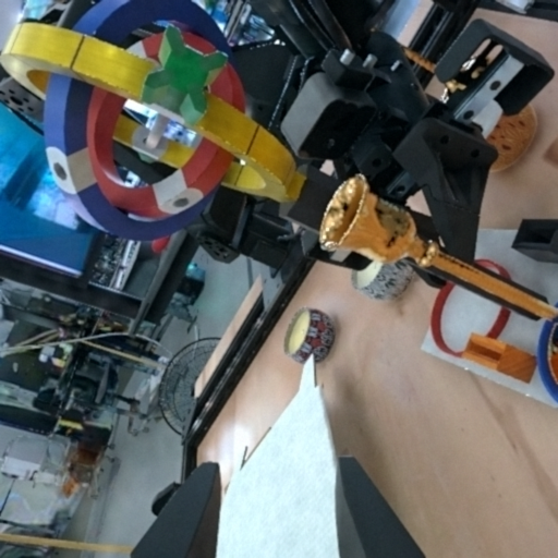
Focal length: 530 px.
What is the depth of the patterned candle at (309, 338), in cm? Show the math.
True size ≈ 6.1 cm
Endpoints: (301, 363), (319, 309)
Apparent size = √((319 - 301)² + (363 - 309)²) = 57 px
Distance = focal length × true size / apparent size = 530 × 6.1 / 57 = 56.7 cm
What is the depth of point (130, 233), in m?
0.23
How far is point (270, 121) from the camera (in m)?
0.43
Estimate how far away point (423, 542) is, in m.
0.34
